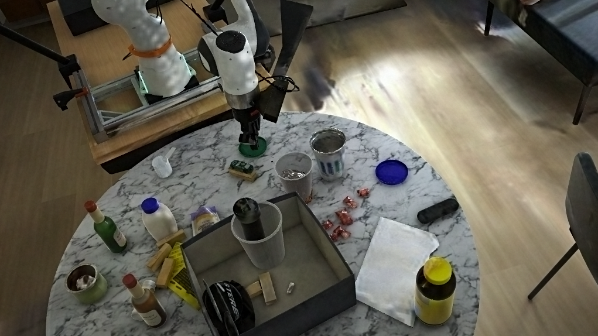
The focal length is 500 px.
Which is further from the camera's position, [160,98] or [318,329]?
[160,98]

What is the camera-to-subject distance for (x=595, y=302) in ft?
5.857

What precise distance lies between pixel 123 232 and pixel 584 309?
159.1cm

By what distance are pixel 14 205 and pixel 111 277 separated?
5.355 feet

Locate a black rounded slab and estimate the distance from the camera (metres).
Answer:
[441, 208], 1.226 metres

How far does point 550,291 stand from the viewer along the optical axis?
183.7cm

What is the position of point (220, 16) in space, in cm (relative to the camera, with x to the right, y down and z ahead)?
(-30.6, -59.2, 193.4)

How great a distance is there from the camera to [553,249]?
195.3 centimetres

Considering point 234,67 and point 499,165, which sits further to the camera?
point 499,165

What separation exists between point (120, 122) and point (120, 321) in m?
0.631

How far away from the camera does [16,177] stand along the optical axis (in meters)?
2.688

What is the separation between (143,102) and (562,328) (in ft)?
5.325

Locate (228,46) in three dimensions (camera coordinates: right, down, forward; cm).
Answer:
(-15.9, -27.5, 112.3)

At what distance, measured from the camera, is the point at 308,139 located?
148.7 cm

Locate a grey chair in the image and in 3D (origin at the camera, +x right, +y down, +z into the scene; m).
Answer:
(585, 232), at (0.756, 0.170, 1.308)

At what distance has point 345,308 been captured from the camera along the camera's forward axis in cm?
109.2

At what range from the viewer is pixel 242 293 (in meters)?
1.126

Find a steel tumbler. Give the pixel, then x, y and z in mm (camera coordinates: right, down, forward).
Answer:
[327,147], at (79, -57, 1363)

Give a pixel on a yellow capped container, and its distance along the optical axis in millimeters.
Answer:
(438, 307), 980 millimeters

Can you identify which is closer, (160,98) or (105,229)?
(105,229)

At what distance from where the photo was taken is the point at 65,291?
1234 mm
